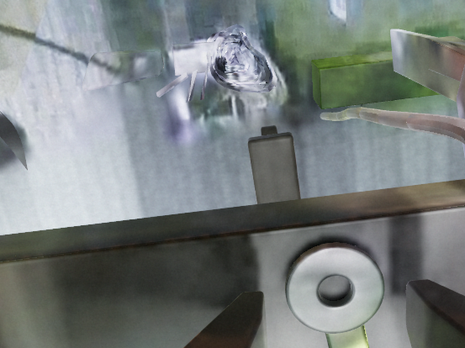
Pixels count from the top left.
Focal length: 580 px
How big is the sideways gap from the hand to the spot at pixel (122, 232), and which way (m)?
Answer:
Approximately 0.04 m to the left.
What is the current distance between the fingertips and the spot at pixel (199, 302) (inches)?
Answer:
My estimate: 1 in.
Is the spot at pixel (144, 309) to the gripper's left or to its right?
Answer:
My answer: left.
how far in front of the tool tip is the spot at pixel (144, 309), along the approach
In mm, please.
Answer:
About 5 mm.
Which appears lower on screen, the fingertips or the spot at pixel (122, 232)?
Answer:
In the image, the fingertips appear lower than the spot at pixel (122, 232).
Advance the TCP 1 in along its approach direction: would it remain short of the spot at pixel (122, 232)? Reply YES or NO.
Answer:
NO.
